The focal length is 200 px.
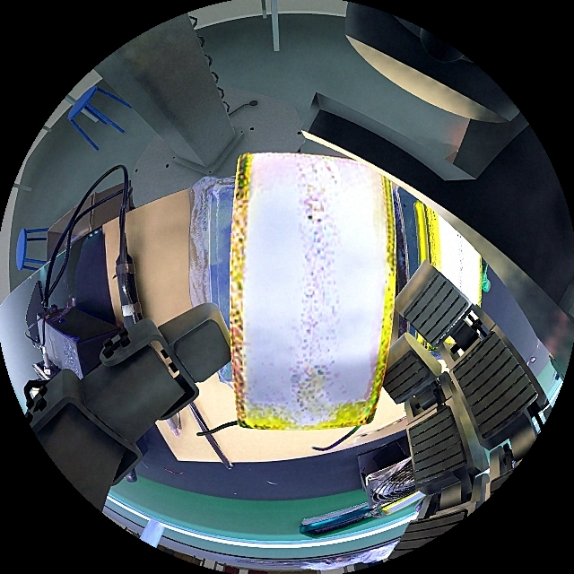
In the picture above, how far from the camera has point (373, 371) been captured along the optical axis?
67 mm

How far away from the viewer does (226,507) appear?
0.189 metres

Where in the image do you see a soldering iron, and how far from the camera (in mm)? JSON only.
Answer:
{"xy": [126, 295], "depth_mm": 135}

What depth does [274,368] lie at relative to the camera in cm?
6.7

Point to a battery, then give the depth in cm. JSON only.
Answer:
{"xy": [285, 351], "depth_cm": 6.6}

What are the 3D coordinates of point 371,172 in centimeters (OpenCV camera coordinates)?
(3.2, -4.3, 6.3)

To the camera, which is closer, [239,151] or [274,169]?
[274,169]

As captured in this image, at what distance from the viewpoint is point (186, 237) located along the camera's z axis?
6.02 inches

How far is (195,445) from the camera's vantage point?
168 mm

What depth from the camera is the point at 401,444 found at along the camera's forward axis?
0.158 m

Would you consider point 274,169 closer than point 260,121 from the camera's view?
Yes

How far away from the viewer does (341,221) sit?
64mm

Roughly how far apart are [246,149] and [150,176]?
0.330 m

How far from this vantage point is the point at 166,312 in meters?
0.157

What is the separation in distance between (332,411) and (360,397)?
0.041 ft

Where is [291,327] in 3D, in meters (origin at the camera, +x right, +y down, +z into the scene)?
(0.002, 0.014, 0.066)

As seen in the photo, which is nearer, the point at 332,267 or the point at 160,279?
the point at 332,267

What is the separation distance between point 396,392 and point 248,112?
0.740 m
